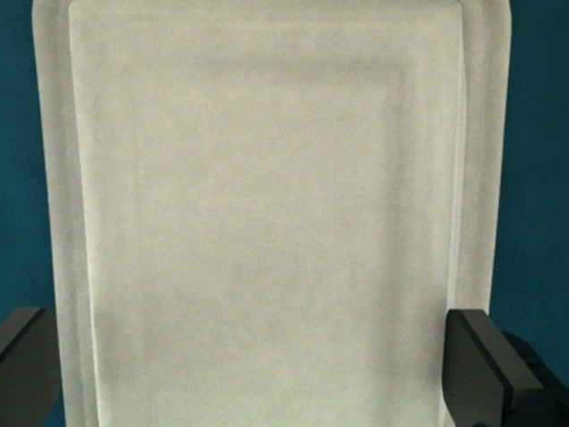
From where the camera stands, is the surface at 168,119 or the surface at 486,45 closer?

surface at 168,119

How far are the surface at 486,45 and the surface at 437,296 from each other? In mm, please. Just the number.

70

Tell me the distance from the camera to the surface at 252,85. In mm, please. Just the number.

134

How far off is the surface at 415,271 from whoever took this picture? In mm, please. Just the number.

144

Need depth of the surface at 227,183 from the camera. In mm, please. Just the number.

139

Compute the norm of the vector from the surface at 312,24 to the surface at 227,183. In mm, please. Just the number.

36

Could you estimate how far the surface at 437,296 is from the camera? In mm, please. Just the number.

146

